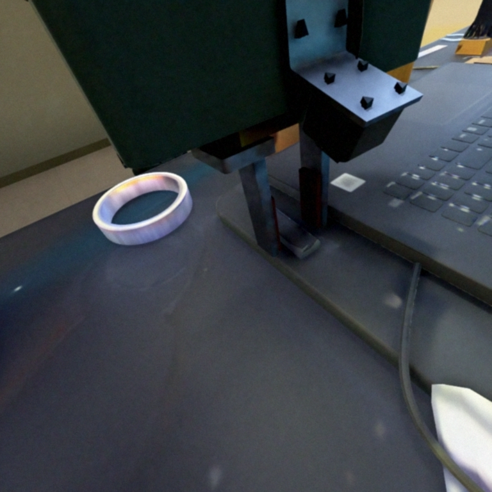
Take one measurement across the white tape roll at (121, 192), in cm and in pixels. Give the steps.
Physical size ≈ 8.7 cm
Opposite edges: (98, 226), (188, 190)
Size in pixels = √((188 − 98)² + (226 − 190)²) = 97 px
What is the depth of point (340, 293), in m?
0.14
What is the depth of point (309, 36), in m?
0.08
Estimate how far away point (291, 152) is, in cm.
22.6
